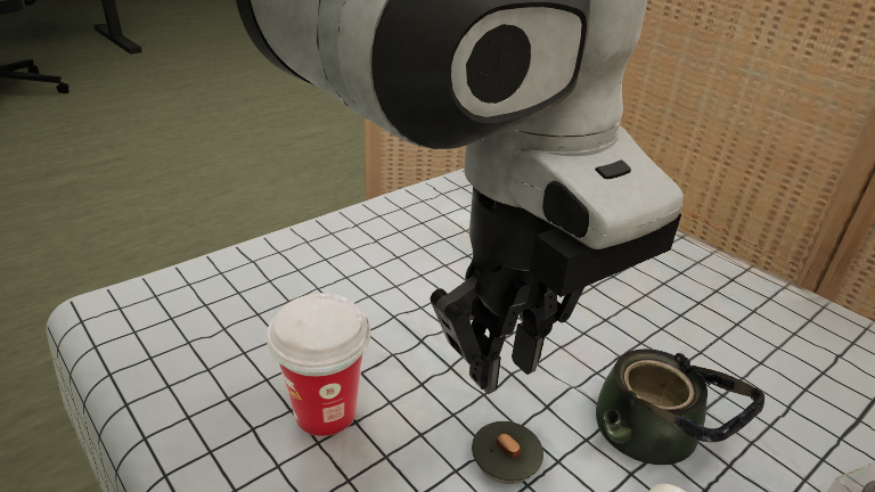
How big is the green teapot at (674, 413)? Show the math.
Actual size ≈ 11.1 cm
Endpoints: (604, 382), (727, 437)
Size in the image = √((727 - 604)² + (437 - 382)²) = 135 px
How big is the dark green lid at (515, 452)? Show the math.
Actual size ≈ 6.0 cm
Endpoints: (473, 452), (543, 452)
Size in the image = 543 - 473 = 70 px
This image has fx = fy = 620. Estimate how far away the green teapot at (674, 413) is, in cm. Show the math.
Distance from the camera = focal length × actual size / size in the image = 620 × 11.1 / 135 = 51.0 cm
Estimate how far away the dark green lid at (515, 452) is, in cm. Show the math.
Distance from the camera = focal length × actual size / size in the image = 620 × 6.0 / 70 = 53.1 cm
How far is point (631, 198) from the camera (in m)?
0.32
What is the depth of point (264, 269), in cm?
74.8
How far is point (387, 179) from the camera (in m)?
1.35
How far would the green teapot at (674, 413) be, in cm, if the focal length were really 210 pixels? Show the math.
Distance from the camera = focal length × actual size / size in the image = 210 × 11.1 / 135 = 17.3 cm
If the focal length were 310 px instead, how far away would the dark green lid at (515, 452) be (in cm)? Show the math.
Distance from the camera = focal length × actual size / size in the image = 310 × 6.0 / 70 = 26.6 cm
